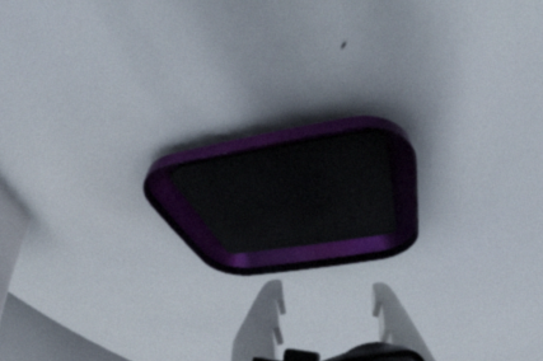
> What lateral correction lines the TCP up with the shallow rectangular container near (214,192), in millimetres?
47 mm left or so.
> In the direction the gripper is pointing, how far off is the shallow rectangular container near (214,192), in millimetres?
The shallow rectangular container near (214,192) is 44 mm ahead.
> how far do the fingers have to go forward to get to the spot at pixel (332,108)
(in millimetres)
45 mm or so.
